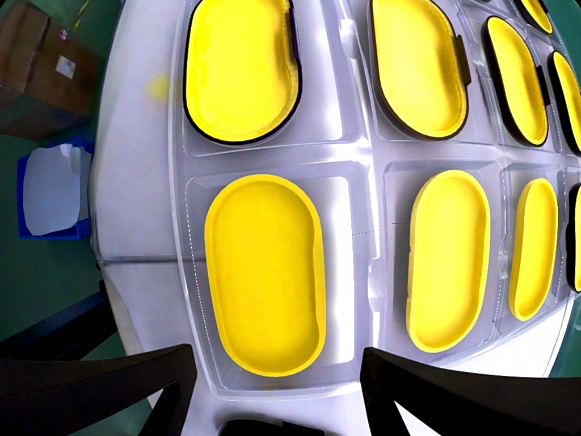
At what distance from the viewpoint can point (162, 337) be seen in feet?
0.337

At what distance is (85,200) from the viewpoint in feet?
2.356

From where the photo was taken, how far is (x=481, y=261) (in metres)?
0.087

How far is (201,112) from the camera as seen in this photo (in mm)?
85

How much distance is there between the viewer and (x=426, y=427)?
10.9 cm

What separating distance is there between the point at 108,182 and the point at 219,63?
77 millimetres

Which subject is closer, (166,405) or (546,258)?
(166,405)

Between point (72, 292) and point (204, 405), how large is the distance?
1404mm

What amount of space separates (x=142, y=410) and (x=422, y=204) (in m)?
1.710

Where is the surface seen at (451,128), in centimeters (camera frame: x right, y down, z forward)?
(6.5, -3.6, 8.0)

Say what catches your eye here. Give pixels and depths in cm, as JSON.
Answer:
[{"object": "yellow insert", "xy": [431, 298], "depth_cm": 9.7}, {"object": "sheet", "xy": [54, 195], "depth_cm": 66.7}]

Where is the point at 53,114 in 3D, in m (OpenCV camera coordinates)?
(-1.045, -0.456, 0.656)

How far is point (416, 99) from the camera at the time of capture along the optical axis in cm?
8.9

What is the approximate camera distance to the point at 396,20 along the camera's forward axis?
0.086m

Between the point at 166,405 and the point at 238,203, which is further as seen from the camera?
the point at 238,203

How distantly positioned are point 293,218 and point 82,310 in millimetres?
690

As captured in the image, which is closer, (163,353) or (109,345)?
(163,353)

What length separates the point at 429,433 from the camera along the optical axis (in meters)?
0.109
